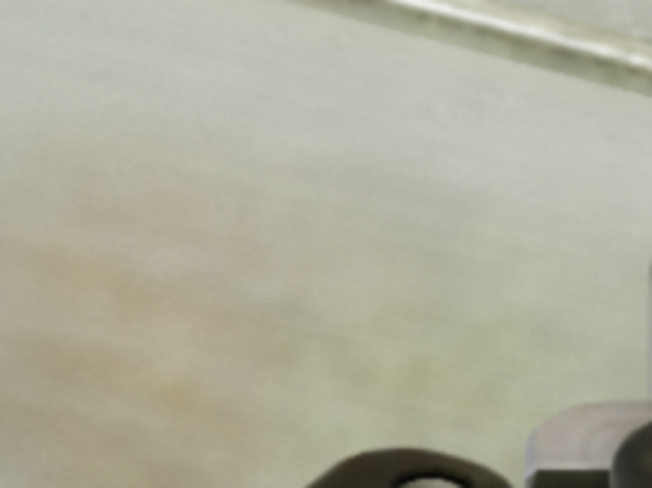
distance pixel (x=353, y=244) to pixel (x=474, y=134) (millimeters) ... 41
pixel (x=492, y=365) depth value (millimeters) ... 288
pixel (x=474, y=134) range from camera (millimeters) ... 328
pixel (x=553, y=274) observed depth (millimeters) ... 307
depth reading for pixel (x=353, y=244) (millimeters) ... 299
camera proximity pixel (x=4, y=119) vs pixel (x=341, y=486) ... pixel (x=341, y=486)
